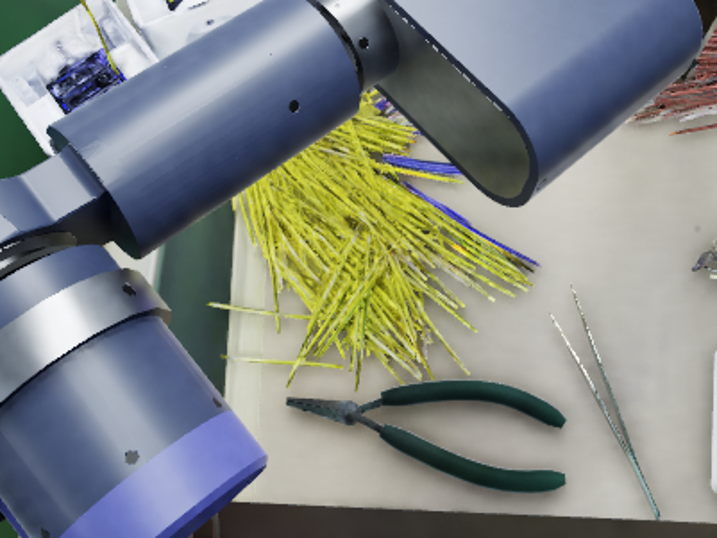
estimated depth of the spot at 25,24: 66.6 centimetres
the spot at 615,122 z distance from camera: 31.6 centimetres
camera range to the pliers near 351,408: 53.3 centimetres
spatial distance the piled yellow wires near 396,213 to the pliers near 351,408: 11.5 centimetres
the piled yellow wires near 396,213 distance to camera: 57.1 centimetres
distance the spot at 615,122 to the spot at 449,86: 5.6 centimetres
the spot at 599,197 farther than the spot at 449,86 by: 25.8 centimetres
d(the spot at 599,197, the spot at 104,113): 35.3 centimetres
